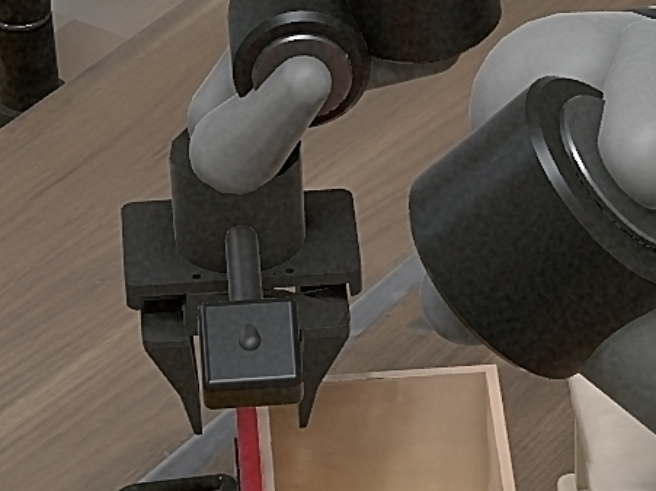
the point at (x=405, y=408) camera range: 2.07 metres
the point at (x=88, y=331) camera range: 2.25 metres
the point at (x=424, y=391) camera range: 2.06 metres
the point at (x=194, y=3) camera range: 2.50 metres
